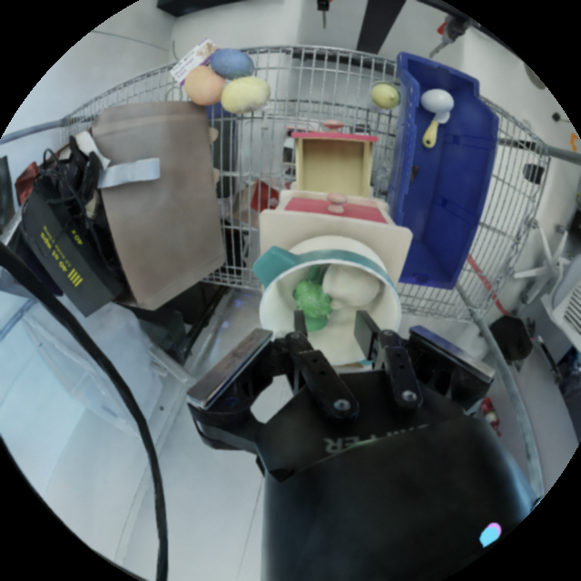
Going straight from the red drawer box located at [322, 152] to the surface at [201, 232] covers 27.6 centimeters.
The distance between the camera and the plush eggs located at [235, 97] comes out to 25.5 centimeters.
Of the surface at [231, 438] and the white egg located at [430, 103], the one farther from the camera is the white egg located at [430, 103].
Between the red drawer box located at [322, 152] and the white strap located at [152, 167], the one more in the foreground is the white strap.
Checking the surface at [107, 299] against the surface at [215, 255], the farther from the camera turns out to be the surface at [215, 255].
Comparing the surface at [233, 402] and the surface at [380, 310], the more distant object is the surface at [380, 310].
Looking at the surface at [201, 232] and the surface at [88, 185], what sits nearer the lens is the surface at [88, 185].
